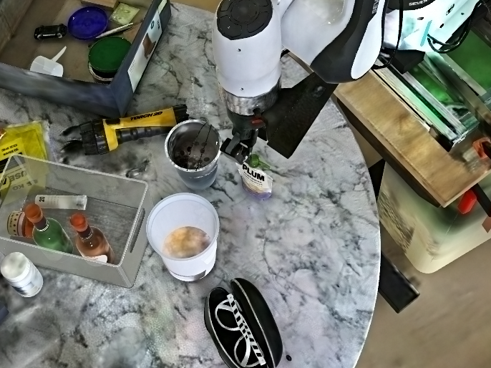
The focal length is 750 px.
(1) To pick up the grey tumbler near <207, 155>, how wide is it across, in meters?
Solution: It's about 0.09 m across.
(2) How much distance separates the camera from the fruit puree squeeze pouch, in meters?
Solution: It's roughly 1.29 m from the lens.
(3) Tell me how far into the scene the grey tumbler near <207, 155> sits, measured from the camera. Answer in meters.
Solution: Roughly 1.26 m.
